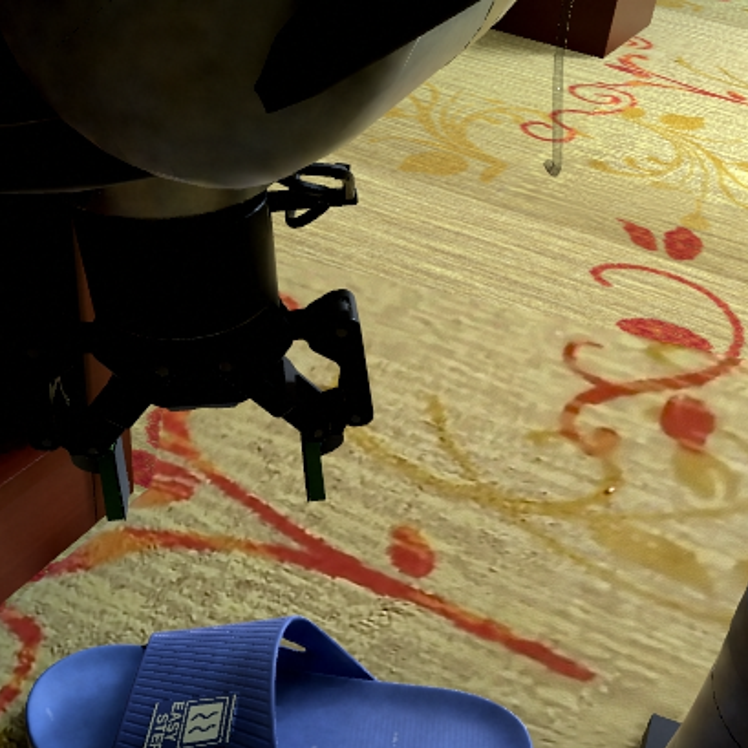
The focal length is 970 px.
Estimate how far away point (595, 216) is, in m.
1.286
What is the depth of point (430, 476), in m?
0.788
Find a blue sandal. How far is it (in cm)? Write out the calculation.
Pixel: (258, 705)
Edges: (25, 723), (528, 734)
Size in pixels = √((528 − 25)² + (734 − 723)²) = 503 px
Physical size ≈ 27.8 cm
Distance from the camera = focal length × physical size / size in pixels = 970 × 27.8 / 503 = 53.6 cm
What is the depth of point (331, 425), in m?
0.451
